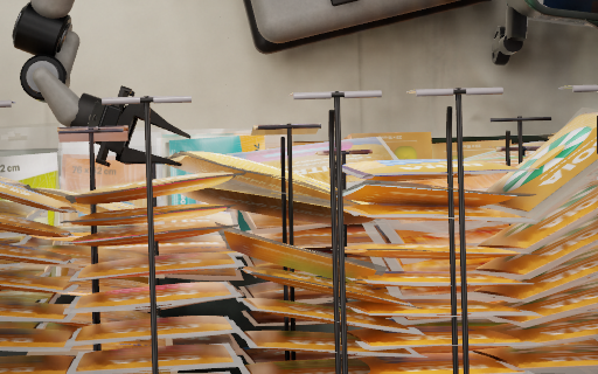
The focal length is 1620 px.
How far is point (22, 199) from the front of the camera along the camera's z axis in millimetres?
1525

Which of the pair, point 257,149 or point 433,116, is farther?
point 433,116

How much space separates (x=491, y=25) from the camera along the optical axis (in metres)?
3.186

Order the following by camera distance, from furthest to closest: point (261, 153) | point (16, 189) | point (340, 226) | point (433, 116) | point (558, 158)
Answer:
point (433, 116) → point (261, 153) → point (558, 158) → point (16, 189) → point (340, 226)

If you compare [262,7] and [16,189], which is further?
[262,7]

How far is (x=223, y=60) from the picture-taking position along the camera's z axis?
3135 mm

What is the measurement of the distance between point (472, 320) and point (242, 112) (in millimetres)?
1046

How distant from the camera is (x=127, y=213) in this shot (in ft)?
5.112

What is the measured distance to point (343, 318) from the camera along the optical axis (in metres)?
1.470

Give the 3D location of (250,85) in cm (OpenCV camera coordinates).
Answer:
(-9.4, -19.6, 313.8)

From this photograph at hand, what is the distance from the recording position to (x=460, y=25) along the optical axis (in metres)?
3.180

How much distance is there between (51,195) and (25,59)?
1187 mm

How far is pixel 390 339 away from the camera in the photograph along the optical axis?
5.233 feet

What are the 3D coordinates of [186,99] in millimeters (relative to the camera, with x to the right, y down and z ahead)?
(-101, -78, 1449)

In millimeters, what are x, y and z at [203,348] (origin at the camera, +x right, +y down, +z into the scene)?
(-98, 166, 1659)

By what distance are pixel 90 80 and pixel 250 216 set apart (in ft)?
2.267

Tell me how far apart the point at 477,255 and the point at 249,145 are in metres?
1.314

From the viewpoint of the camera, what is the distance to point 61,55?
2.040 metres

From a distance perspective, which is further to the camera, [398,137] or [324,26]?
[324,26]

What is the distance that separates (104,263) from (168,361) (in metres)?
0.167

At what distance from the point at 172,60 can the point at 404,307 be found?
161.2 centimetres

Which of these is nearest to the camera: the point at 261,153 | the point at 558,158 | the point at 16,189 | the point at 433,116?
the point at 16,189

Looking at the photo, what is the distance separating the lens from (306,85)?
3148mm
